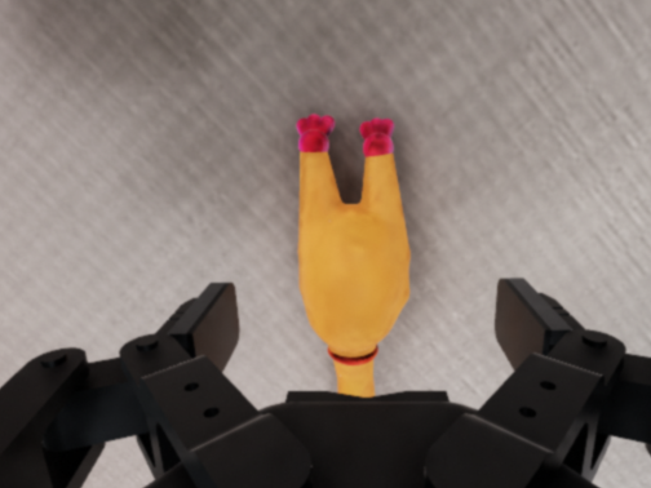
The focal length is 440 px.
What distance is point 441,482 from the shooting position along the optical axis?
53 mm

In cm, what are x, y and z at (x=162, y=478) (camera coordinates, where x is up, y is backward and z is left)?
(-3.6, -6.9, 2.4)

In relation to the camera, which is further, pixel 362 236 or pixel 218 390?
pixel 362 236

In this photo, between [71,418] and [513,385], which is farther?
[71,418]

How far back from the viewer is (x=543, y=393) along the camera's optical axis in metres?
0.07

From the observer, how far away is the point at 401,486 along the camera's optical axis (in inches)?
2.49

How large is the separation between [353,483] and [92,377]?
0.07 m

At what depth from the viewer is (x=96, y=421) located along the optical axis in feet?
0.33

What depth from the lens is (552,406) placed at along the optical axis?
69mm

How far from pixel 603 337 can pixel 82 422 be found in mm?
115

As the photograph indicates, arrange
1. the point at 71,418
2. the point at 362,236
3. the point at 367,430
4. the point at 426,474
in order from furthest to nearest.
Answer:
the point at 362,236
the point at 71,418
the point at 367,430
the point at 426,474

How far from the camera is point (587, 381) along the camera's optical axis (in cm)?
7.4

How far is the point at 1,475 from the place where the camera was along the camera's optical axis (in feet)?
0.24

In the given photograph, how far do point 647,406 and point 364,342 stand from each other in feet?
0.35

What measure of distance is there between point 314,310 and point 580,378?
119 millimetres

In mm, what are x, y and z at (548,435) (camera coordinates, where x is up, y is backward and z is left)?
(-28, -63, -33)

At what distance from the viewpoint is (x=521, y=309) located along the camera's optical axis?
0.12 metres

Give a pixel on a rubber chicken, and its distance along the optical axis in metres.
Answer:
(335, 270), 0.173 metres
